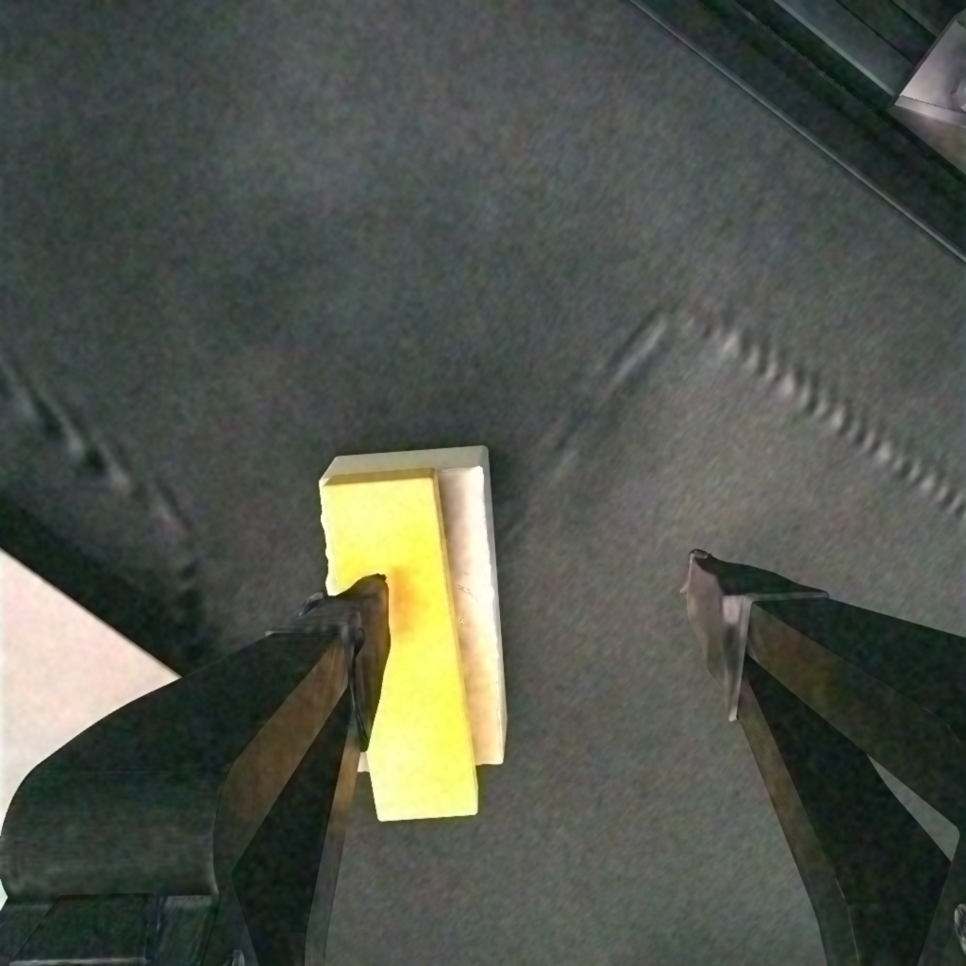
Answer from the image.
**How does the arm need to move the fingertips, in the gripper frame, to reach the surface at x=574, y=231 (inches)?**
right by 0.5, then up by 2.1, then forward by 2.2

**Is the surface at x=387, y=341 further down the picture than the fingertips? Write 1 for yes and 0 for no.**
0

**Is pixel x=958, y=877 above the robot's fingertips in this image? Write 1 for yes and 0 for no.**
0

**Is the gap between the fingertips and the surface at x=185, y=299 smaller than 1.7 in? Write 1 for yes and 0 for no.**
0

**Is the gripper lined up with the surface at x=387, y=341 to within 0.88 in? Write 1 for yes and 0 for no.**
0

